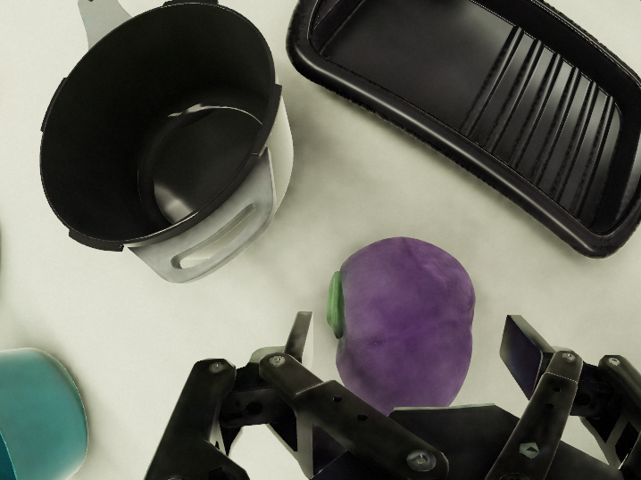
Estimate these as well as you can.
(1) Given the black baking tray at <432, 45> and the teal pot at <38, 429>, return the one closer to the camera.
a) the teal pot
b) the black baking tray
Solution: a) the teal pot
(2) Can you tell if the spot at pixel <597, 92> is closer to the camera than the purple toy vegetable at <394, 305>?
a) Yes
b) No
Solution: b) No
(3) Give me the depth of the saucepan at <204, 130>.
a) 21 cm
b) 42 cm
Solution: a) 21 cm
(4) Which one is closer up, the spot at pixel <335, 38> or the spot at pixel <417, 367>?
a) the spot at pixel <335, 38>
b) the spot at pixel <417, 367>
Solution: b) the spot at pixel <417, 367>
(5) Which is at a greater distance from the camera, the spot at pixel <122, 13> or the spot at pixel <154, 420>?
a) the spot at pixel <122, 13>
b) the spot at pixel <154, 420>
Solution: b) the spot at pixel <154, 420>
